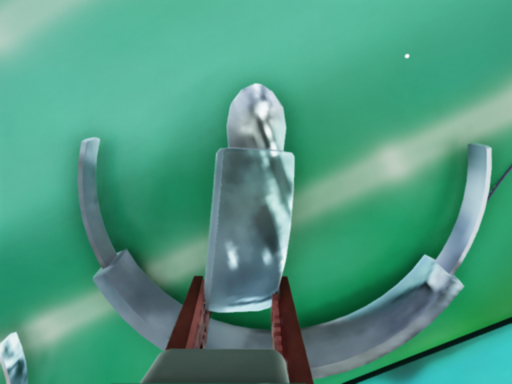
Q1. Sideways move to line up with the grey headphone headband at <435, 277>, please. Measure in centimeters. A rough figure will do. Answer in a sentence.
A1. Centering the tool tip on the grey headphone headband at <435, 277> calls for a sideways translation of 9 centimetres to the right.

